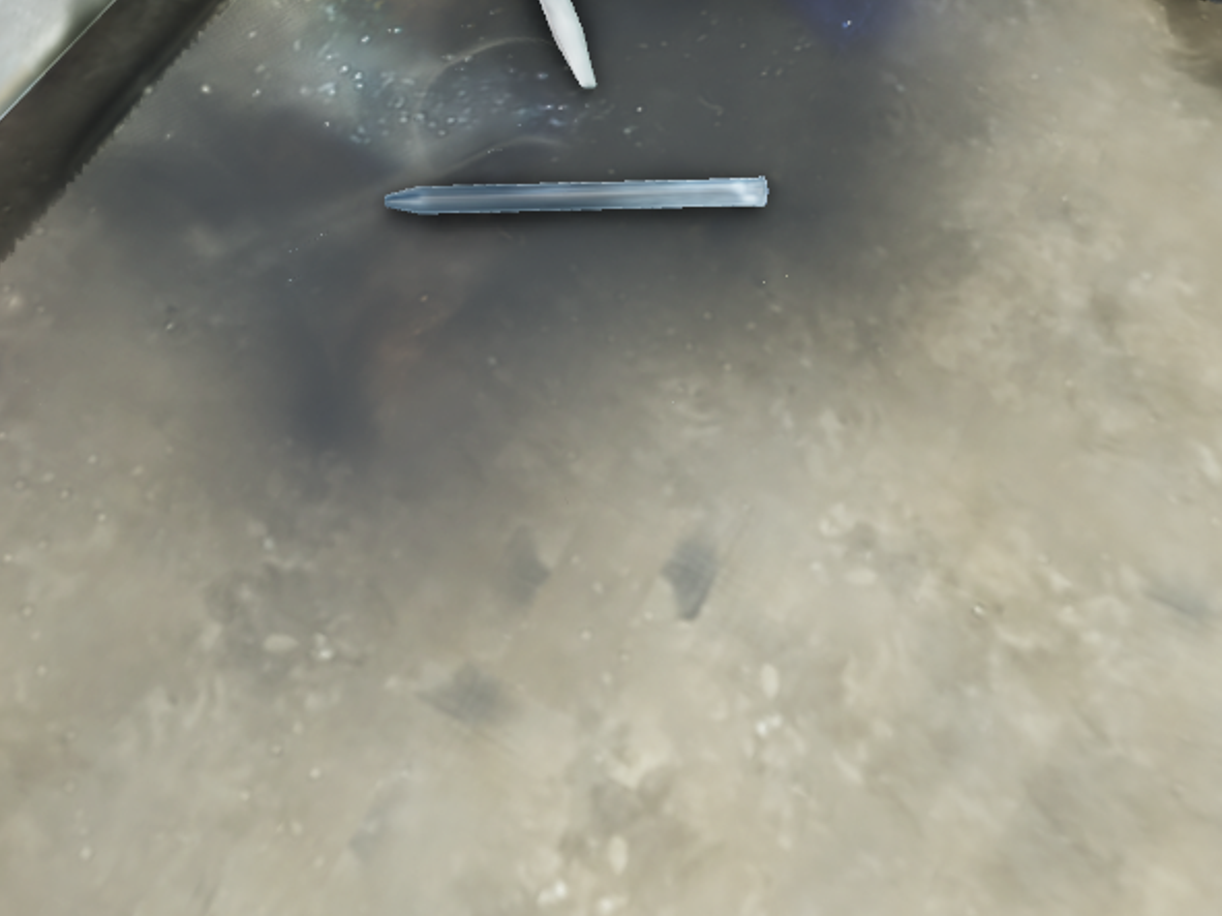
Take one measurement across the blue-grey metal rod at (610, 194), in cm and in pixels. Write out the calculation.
Real span ≈ 21.5 cm
Endpoints: (385, 200), (766, 191)
Span in pixels = √((766 − 385)² + (200 − 191)²) = 381 px
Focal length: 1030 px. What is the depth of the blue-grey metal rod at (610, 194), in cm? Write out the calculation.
Depth = focal length × real span / span in pixels = 1030 × 21.5 / 381 = 58.1 cm
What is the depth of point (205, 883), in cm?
45.9
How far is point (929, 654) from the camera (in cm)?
50.7
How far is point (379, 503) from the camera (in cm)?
52.4
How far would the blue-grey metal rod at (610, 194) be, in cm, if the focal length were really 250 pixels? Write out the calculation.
Depth = focal length × real span / span in pixels = 250 × 21.5 / 381 = 14.1 cm
